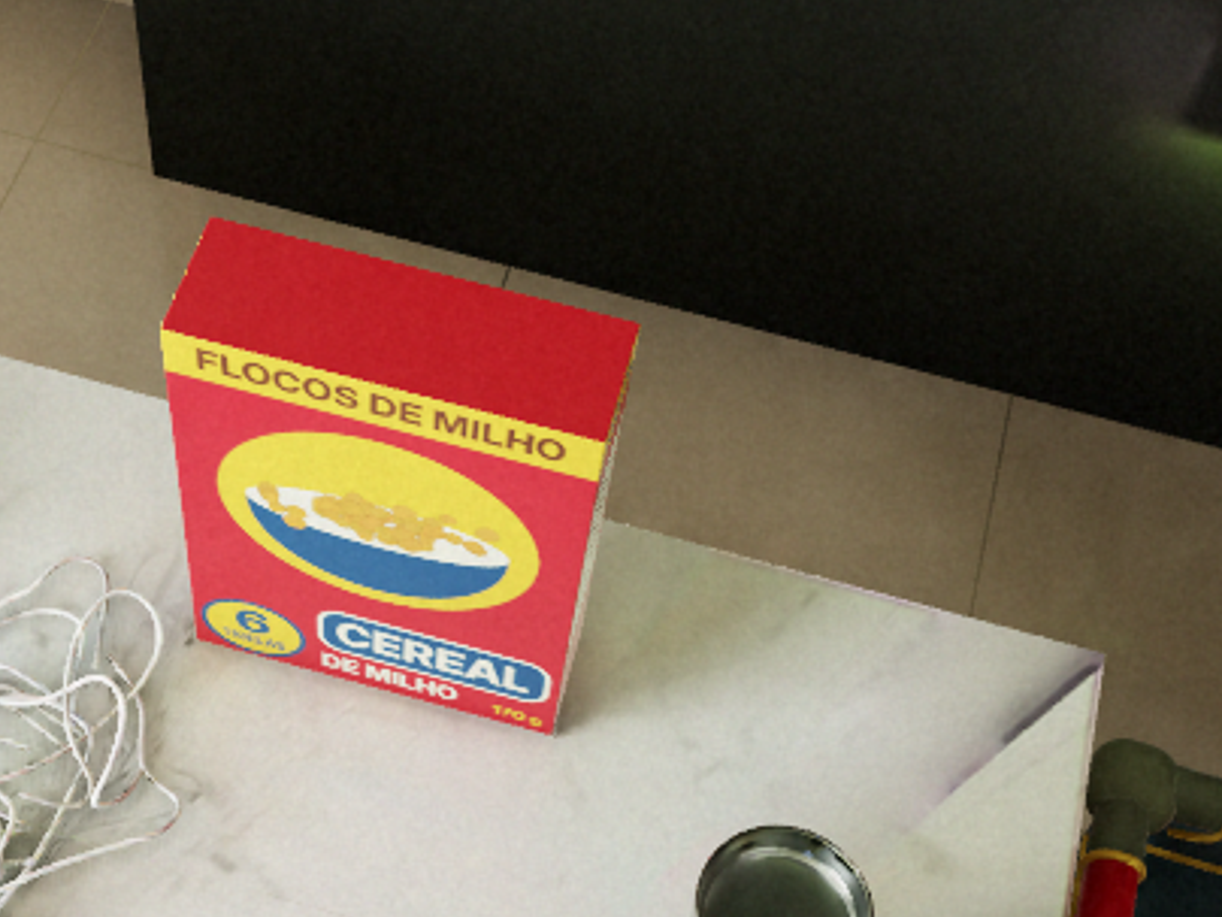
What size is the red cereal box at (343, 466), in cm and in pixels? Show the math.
Physical size ~ 22.0 cm
Edge pixels: (173, 423), (601, 531)
Size in pixels = sqrt((601 - 173)**2 + (531 - 423)**2) = 441 px
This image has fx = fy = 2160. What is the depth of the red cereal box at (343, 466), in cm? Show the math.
Distance from the camera = focal length * physical size / size in pixels = 2160 * 22.0 / 441 = 107.8 cm
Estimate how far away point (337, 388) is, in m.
1.007
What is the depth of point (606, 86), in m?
2.277
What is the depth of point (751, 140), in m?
2.283
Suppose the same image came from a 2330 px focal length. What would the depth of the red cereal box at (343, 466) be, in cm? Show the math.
Distance from the camera = focal length * physical size / size in pixels = 2330 * 22.0 / 441 = 116.2 cm
